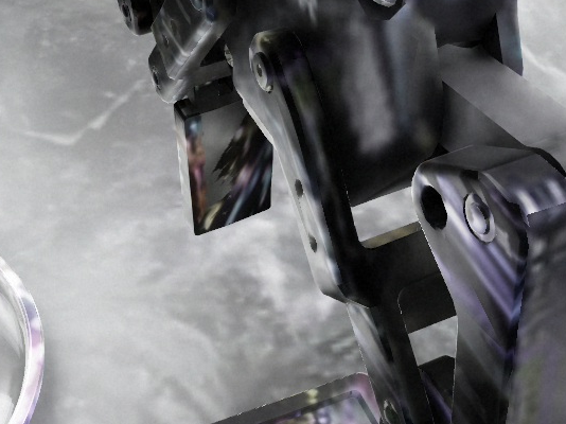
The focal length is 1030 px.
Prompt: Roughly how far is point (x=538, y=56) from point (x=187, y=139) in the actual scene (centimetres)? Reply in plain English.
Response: My estimate is 32.5cm.

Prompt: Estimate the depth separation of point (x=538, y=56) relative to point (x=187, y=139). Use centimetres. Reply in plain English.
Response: That's about 28.3cm.

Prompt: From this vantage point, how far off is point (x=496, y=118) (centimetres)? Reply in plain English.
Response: The camera is 12.7cm from point (x=496, y=118).

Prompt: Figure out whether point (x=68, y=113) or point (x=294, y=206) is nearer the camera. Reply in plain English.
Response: I'd say point (x=294, y=206).

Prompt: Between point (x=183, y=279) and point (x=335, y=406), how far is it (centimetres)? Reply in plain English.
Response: About 10.3cm.

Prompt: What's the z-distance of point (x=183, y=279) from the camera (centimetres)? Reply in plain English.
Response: Depth: 40.9cm.

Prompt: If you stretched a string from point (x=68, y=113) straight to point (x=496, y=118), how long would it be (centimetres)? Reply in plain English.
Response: 38.4cm or so.

